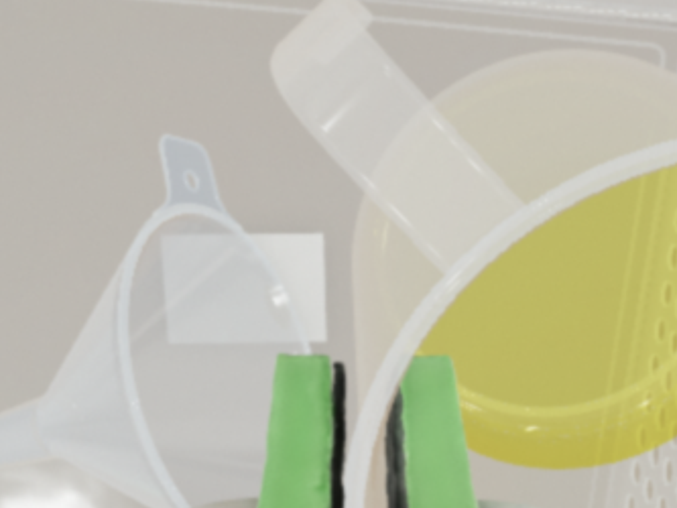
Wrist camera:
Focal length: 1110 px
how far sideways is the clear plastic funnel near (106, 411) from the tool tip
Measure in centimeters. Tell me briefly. From here, 6.3 cm left.
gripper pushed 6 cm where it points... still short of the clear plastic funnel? yes
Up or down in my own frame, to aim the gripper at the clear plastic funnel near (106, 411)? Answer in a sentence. You'd move down.
